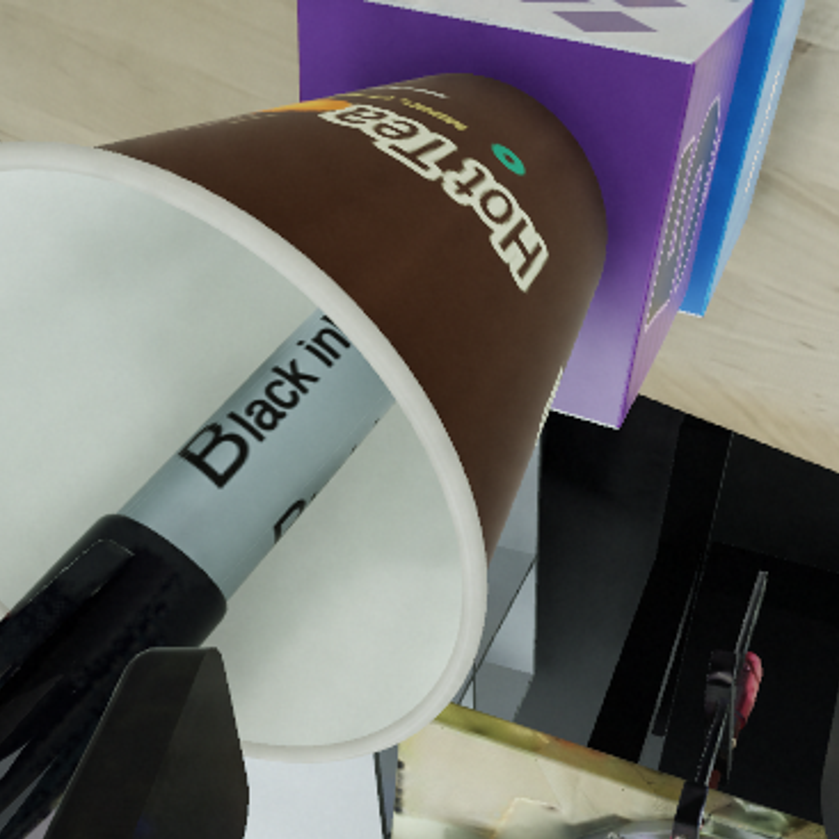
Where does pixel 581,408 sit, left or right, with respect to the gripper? Looks like right.
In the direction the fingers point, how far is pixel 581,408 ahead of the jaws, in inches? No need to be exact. 5 in more.
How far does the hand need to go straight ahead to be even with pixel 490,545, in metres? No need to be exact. About 0.03 m.
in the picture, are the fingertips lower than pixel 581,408 Yes.
